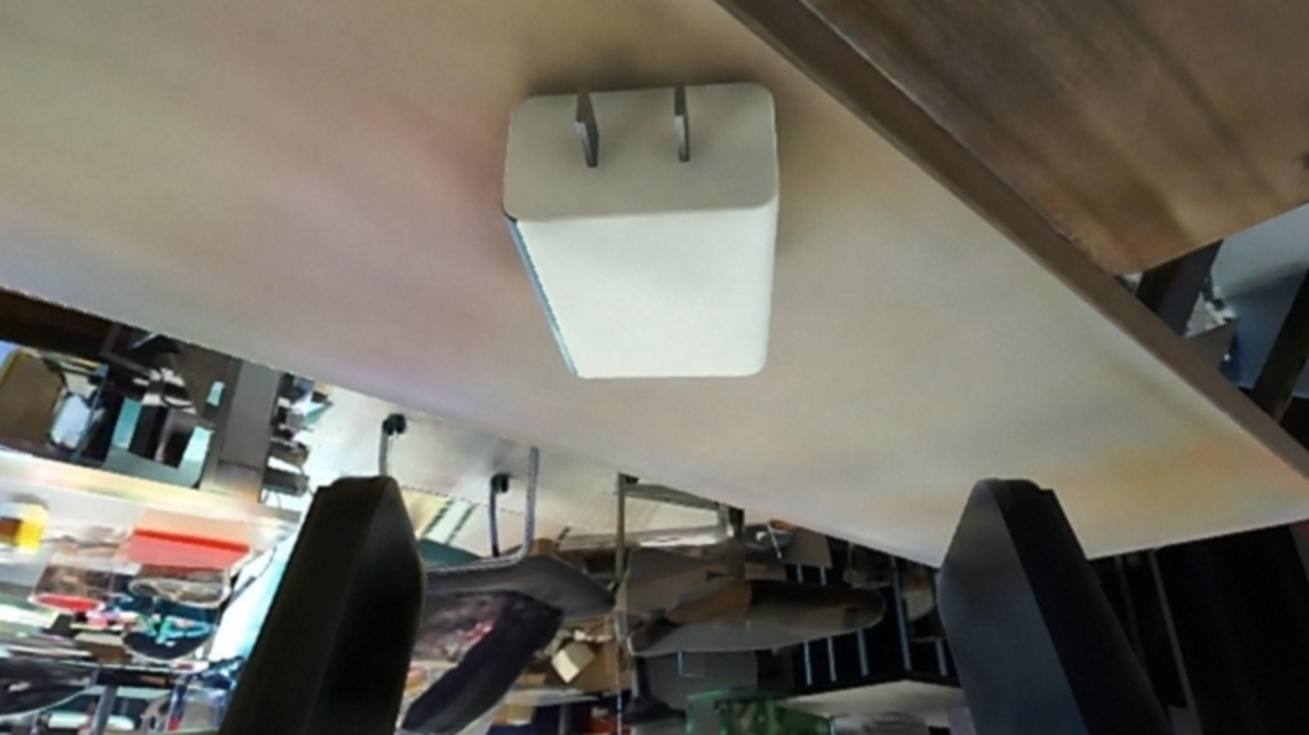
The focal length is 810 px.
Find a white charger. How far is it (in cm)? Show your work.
Pixel: (679, 217)
Edge pixels: (511, 231), (776, 228)
Size in pixels = √((776 - 511)² + (231 - 228)²) = 265 px
Actual size ≈ 3.7 cm
Depth = focal length × actual size / size in pixels = 810 × 3.7 / 265 = 11.3 cm
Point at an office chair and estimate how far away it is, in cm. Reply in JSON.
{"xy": [720, 622], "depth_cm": 194.3}
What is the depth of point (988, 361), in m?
0.20
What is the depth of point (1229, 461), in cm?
25.4
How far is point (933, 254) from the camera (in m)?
0.16
